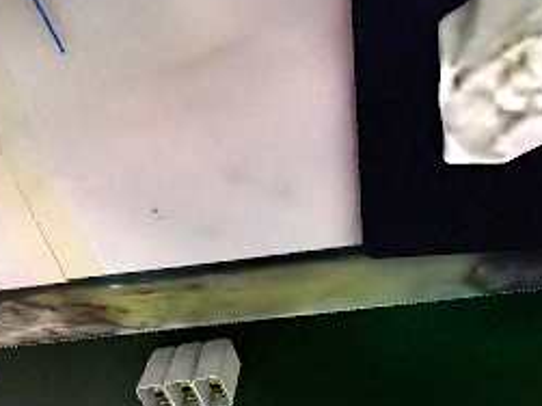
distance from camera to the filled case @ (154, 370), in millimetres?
439

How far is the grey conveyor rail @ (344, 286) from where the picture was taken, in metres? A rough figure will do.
0.39

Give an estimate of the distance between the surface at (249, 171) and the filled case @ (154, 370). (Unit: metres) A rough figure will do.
0.20

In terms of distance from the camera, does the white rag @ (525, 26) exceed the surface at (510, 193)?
no

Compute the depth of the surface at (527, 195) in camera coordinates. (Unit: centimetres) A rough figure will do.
34

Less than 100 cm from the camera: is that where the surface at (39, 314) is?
yes

